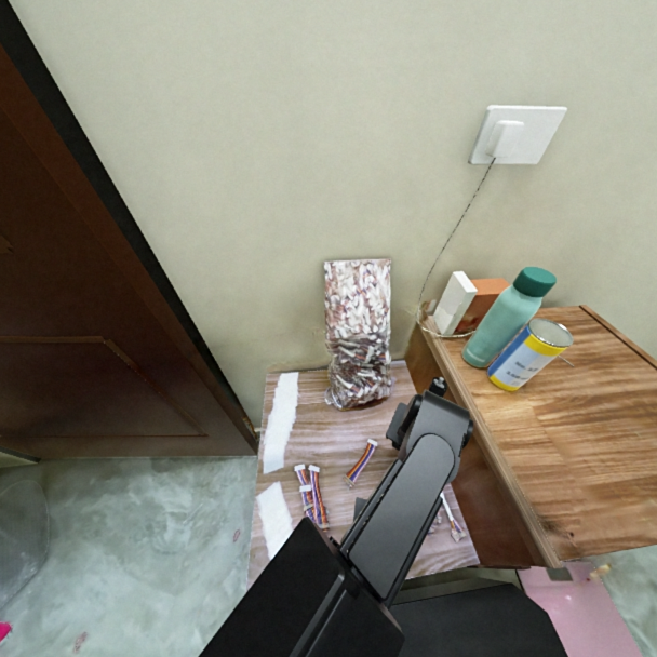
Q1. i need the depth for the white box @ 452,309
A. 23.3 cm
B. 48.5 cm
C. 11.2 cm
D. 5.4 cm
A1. B.

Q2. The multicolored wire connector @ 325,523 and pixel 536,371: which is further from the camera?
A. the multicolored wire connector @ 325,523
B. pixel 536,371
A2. A.

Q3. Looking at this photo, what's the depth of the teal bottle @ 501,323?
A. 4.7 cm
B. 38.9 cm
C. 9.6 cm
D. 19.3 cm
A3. B.

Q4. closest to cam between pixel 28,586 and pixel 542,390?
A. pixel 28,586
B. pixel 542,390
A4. B.

